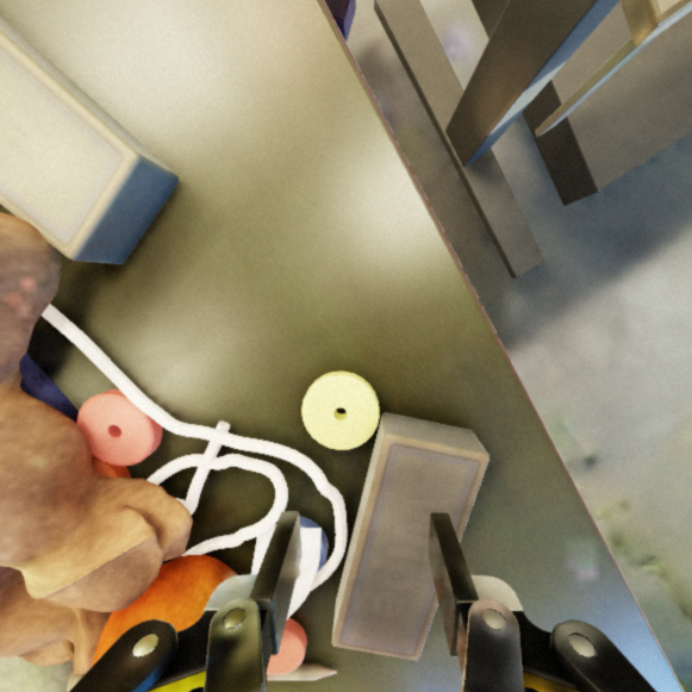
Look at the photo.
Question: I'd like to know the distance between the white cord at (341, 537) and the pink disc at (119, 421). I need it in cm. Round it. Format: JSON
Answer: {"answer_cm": 13}

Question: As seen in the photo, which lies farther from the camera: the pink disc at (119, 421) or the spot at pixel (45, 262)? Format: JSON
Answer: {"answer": "pink disc at (119, 421)"}

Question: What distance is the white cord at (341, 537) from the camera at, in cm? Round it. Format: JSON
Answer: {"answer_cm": 17}

